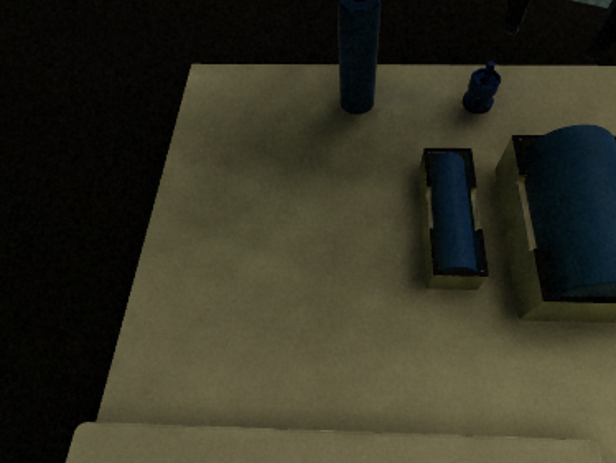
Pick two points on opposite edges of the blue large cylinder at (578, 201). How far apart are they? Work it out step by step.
Actual span: about 5.9 cm
Edges: (556, 130), (608, 296)
Span in the image = sqrt((608 - 556)^2 + (296 - 130)^2) = 174 px
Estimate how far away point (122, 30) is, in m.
0.226
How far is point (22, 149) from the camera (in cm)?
19.1
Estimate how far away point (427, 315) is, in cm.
14.6
